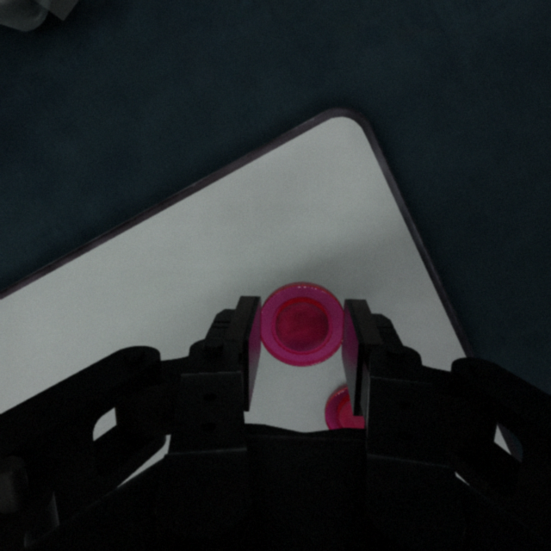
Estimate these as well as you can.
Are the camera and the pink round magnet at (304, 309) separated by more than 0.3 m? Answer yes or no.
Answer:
No.
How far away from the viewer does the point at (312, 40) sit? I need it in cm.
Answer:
Roughly 16.8 cm from the viewpoint.
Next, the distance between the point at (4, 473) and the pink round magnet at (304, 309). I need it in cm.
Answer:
~9.8 cm
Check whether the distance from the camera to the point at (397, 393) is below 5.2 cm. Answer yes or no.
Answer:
No.
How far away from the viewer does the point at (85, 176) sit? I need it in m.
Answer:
0.187 m or so.
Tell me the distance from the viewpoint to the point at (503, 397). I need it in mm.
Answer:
I'd say 95 mm.
